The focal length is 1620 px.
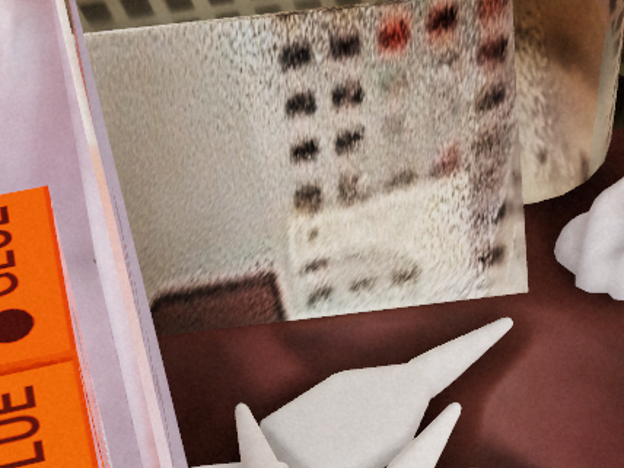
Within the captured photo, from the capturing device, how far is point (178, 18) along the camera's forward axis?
0.46 metres

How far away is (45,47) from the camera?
1.112 feet

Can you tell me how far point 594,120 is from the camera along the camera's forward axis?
0.54 meters

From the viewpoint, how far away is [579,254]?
1.738ft

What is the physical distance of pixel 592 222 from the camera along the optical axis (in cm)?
52.4

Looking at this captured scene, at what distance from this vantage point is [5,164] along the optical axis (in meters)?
0.36

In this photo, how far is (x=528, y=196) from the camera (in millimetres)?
553

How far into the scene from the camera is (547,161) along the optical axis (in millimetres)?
540

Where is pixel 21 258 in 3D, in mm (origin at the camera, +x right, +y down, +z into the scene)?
(-45, 4, 250)

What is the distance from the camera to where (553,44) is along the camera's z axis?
0.50 meters
